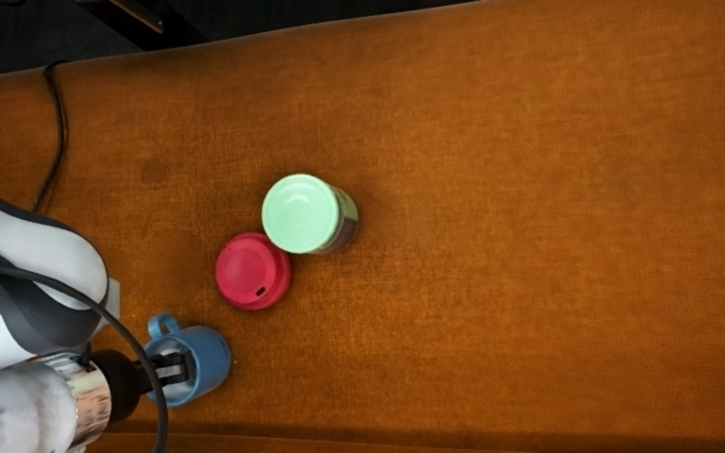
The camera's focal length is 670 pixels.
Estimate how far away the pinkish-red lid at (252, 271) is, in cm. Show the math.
Physical size: about 9.3 cm
Edges: (222, 247), (281, 296)
Apparent size = sqrt((281 - 222)^2 + (296 - 247)^2) = 77 px
Distance from the camera = focal length * physical size / apparent size = 670 * 9.3 / 77 = 80.9 cm
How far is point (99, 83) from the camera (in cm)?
93.5
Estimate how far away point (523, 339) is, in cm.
75.0
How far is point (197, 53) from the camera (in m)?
0.921
